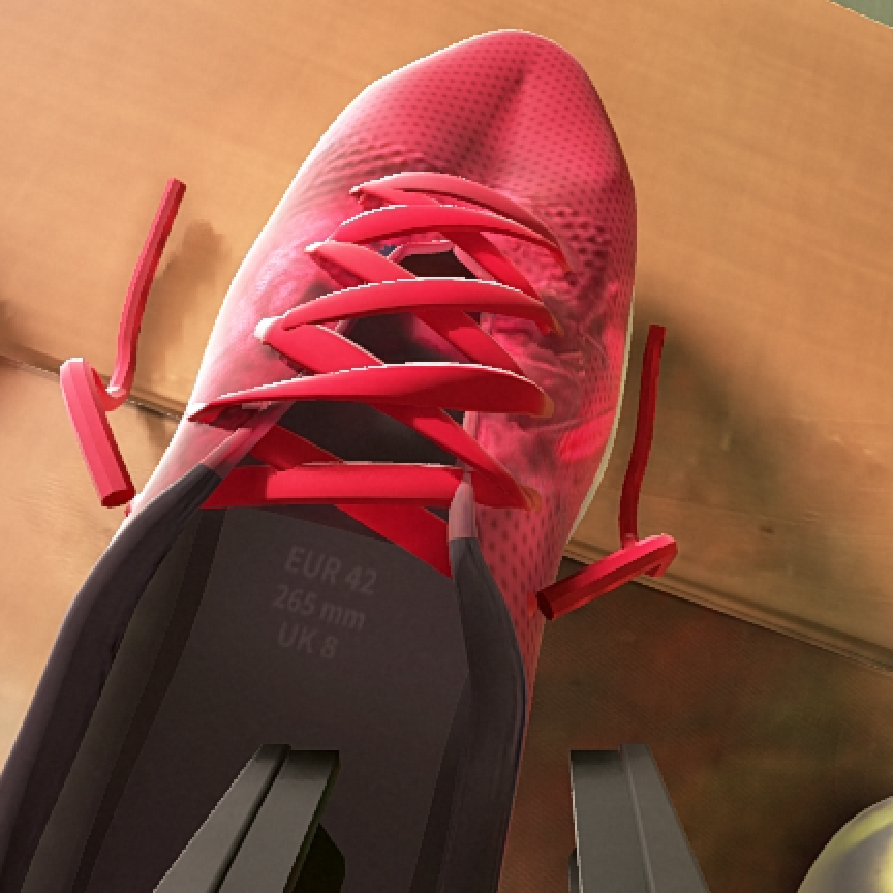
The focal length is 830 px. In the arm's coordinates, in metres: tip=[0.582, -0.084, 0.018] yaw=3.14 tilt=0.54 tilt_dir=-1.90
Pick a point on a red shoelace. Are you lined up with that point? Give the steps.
Red shoelace: at (100, 439)
Where the gripper would land: (426, 783)
Offset right in the image ≈ -0.058 m
Offset up in the image ≈ 0.055 m
Image right, in the arm's axes = (cos(yaw), sin(yaw)) = (cos(3.14), sin(3.14)) = (-1.000, 0.002)
Image up, in the arm's axes = (-sin(yaw), cos(yaw)) = (-0.002, -1.000)
Move = offset right × image right + offset up × image up = -0.058 × (-1.000, 0.002) + 0.055 × (-0.002, -1.000) = (0.058, -0.055) m
Goal = tip + move = (0.582, -0.084) + (0.058, -0.055) = (0.640, -0.139) m
Distance to move = √(0.058² + (-0.055)²) = 0.080 m
Lined up (within 0.02 m)? 0.080 ≥ 0.02, so no
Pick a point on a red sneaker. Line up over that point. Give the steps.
Red sneaker: at (495, 445)
Where the gripper would land: (426, 783)
Offset right in the image ≈ 0.003 m
Offset up in the image ≈ 0.055 m
Image right, in the arm's axes = (cos(yaw), sin(yaw)) = (cos(3.14), sin(3.14)) = (-1.000, 0.002)
Image up, in the arm's axes = (-sin(yaw), cos(yaw)) = (-0.002, -1.000)
Move = offset right × image right + offset up × image up = 0.003 × (-1.000, 0.002) + 0.055 × (-0.002, -1.000) = (-0.003, -0.055) m
Goal = tip + move = (0.582, -0.084) + (-0.003, -0.055) = (0.579, -0.139) m
Distance to move = √((-0.003)² + (-0.055)²) = 0.055 m
Lined up already (within 0.02 m)? 0.055 ≥ 0.02, so no
